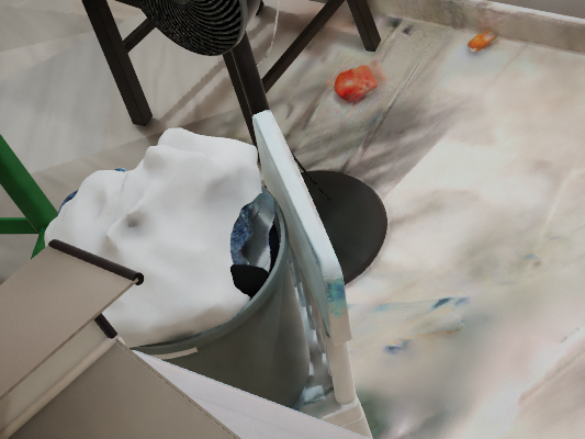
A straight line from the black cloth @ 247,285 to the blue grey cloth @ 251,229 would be 0.10 m long.
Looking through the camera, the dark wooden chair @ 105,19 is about 3.38 m away.
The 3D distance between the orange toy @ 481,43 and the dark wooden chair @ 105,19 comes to 0.76 m.
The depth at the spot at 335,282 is 2.39 m.
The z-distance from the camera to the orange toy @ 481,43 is 3.51 m.
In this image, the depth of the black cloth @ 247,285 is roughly 2.42 m.
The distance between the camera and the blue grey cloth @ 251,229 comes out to 2.49 m.
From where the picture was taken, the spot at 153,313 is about 2.37 m away.
